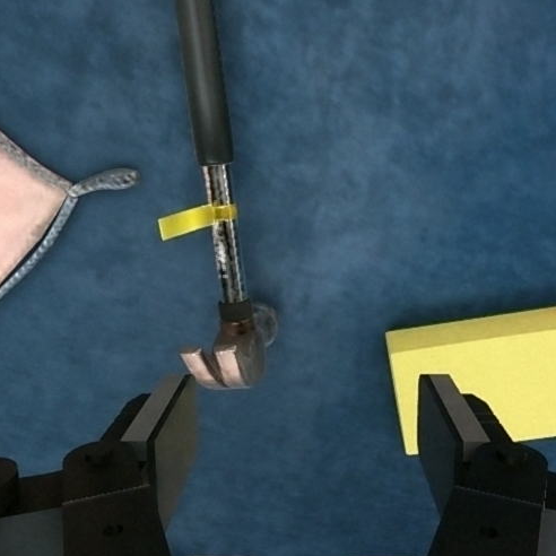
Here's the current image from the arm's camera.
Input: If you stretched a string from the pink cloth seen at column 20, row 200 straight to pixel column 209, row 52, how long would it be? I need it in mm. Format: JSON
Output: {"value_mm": 130}
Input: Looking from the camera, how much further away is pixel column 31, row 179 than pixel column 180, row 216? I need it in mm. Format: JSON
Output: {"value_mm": 50}
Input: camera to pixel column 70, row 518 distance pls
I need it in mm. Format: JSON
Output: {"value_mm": 83}
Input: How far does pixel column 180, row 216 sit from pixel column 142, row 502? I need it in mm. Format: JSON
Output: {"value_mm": 185}
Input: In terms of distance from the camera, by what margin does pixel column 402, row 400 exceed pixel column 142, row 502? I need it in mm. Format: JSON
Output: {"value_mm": 240}
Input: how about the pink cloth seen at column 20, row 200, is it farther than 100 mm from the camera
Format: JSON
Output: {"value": true}
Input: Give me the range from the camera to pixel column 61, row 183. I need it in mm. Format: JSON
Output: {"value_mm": 311}
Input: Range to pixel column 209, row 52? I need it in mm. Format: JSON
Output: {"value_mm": 254}
